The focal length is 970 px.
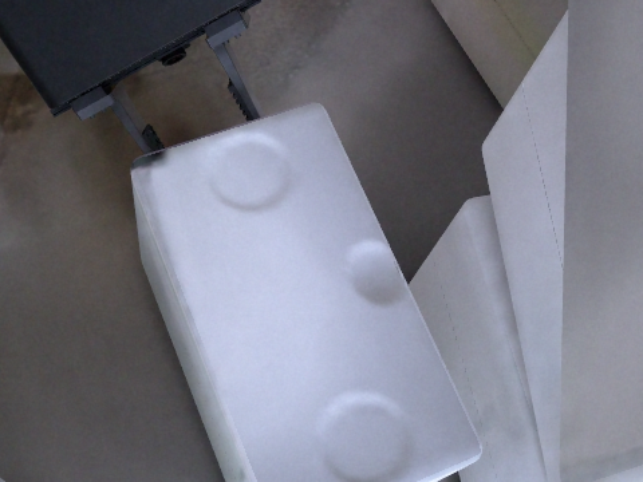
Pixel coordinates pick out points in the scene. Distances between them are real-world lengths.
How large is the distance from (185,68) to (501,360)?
344mm

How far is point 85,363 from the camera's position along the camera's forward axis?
64.5 centimetres

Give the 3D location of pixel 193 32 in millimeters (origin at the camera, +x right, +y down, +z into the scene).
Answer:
(-75, -122, 568)

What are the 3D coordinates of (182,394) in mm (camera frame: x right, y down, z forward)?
(-92, 102, 646)

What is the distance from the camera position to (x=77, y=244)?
2.210ft

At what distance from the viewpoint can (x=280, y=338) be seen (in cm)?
50.9

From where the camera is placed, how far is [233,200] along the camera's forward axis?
0.536m

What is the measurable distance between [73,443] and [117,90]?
229mm

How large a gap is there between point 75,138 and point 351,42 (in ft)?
0.741

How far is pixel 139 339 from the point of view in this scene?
65.6cm

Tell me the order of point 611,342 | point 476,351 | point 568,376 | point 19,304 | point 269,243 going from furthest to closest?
point 19,304, point 476,351, point 269,243, point 568,376, point 611,342

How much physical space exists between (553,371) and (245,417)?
155 mm

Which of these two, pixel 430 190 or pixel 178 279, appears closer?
pixel 178 279

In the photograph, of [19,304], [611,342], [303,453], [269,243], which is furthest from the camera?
[19,304]

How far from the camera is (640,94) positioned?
32.1 cm

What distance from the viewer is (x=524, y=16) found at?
67.6cm

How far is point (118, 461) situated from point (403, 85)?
13.85 inches

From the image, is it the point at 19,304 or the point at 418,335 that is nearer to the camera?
the point at 418,335

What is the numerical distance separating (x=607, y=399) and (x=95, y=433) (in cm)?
40.5

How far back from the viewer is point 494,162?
1.775 ft

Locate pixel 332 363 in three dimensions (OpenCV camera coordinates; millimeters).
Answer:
(6, 64, 508)

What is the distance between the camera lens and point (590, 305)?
33.8cm

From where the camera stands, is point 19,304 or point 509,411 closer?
point 509,411
